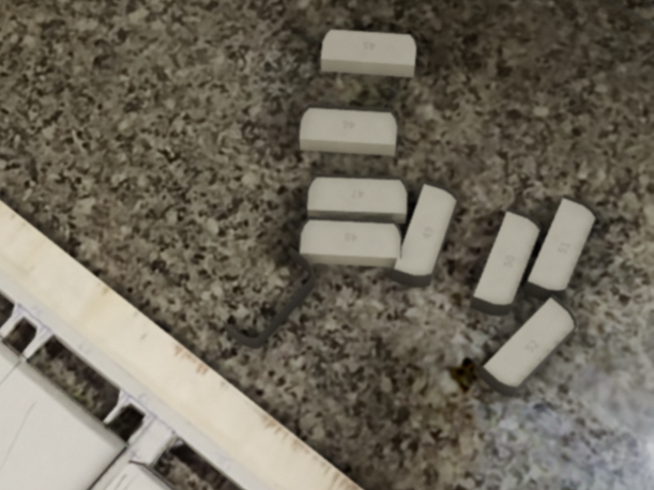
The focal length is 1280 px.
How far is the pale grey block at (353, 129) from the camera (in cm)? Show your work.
Physical size ≈ 6.9 cm
Opposite edges: (298, 126), (397, 132)
Size in pixels = √((397 − 298)² + (132 − 126)²) = 99 px
Distance from the camera = focal length × physical size ÷ size in pixels = 1280 × 6.9 ÷ 99 = 89.2 cm
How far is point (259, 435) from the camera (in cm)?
82.0
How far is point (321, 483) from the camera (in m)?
0.806
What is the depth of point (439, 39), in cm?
93.8
